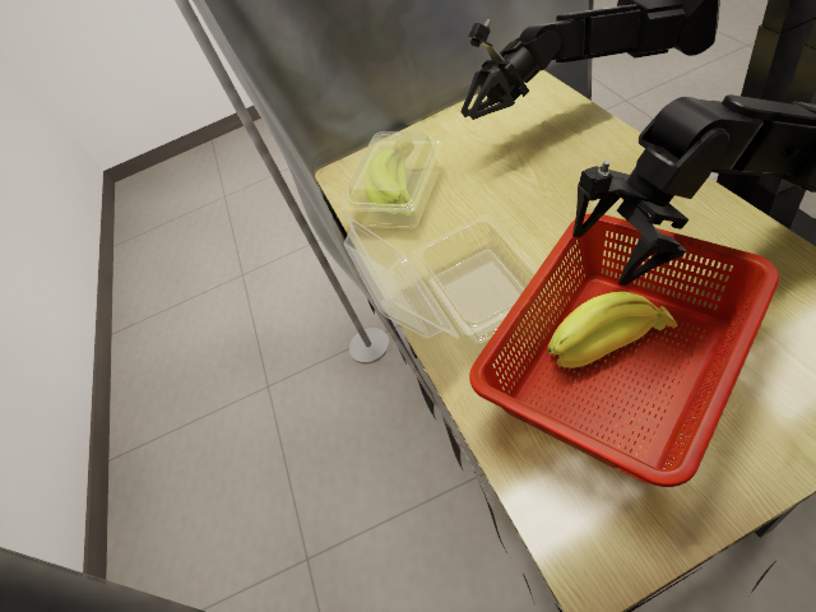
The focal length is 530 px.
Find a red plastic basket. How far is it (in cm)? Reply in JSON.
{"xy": [747, 274], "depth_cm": 68.2}
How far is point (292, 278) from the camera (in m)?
2.119
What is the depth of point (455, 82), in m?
1.204
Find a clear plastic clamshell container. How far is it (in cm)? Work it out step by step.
Pixel: (379, 185)
Endpoints: (373, 226), (412, 131)
Apparent size = sqrt((412 - 373)**2 + (226 - 131)**2) = 103 px
Actual size ~ 20.3 cm
Distance from the camera = focal length * actual size / apparent size = 530 * 20.3 / 103 = 104.5 cm
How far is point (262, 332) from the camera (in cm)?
198.0
